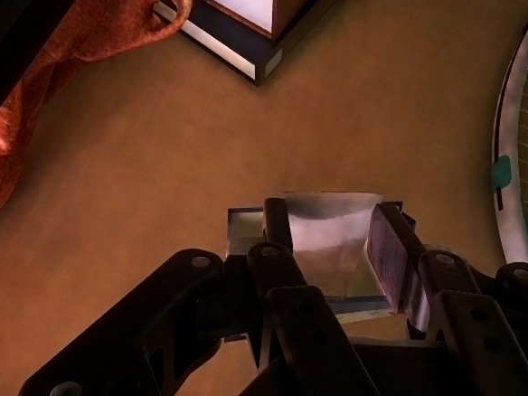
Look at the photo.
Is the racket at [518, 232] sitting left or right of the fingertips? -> right
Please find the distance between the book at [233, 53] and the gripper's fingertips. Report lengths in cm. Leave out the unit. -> 19.7
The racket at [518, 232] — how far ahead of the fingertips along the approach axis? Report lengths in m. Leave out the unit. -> 0.097
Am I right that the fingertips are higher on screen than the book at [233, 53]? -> no
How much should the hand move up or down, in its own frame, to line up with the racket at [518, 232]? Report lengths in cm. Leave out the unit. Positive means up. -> -5.4
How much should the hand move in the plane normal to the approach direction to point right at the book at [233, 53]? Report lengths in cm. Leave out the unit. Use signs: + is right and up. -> [-3.9, 4.0]
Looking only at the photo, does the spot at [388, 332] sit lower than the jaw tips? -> yes
